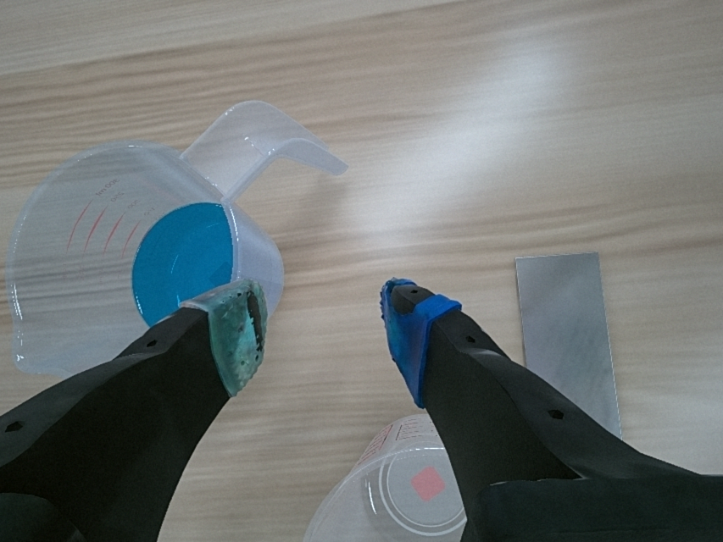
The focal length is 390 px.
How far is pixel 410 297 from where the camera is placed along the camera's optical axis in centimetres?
9.5

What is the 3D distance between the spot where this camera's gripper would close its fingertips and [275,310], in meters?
0.12

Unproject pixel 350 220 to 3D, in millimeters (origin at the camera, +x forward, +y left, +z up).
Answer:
(230, 6, 30)

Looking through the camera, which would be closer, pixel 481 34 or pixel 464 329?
pixel 464 329

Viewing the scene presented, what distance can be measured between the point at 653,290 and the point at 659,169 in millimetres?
66

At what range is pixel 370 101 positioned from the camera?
0.772ft

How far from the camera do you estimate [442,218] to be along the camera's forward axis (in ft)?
0.73

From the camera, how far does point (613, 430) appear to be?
7.84 inches

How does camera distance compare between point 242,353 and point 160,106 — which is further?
point 160,106

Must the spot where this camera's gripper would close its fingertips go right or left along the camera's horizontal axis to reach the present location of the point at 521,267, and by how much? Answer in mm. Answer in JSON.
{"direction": "right", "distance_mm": 98}

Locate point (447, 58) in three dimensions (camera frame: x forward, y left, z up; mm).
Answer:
(232, -51, 126)

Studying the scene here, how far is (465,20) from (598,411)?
23.2 cm

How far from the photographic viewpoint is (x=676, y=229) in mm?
207

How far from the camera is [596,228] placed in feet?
0.70

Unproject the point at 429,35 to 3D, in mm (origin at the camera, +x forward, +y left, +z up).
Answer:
(234, -41, 141)

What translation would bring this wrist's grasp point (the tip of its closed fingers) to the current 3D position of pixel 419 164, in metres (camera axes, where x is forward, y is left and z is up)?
(0.105, -0.044, 0.065)

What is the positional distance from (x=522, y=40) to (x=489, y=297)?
0.15 m

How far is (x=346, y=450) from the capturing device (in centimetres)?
21.8

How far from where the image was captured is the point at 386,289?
0.346ft

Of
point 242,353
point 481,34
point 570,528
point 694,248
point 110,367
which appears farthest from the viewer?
point 481,34

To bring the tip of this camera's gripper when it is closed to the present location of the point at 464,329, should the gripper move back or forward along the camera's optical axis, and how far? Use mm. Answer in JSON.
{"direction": "back", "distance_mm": 40}

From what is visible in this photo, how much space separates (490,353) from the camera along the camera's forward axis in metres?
0.07

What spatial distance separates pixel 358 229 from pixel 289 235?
0.04m

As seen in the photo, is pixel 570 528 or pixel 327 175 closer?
pixel 570 528

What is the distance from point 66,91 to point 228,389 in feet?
0.89

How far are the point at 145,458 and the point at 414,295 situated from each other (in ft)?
0.21

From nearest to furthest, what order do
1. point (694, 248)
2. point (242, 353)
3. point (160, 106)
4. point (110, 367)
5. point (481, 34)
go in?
point (110, 367) → point (242, 353) → point (694, 248) → point (481, 34) → point (160, 106)
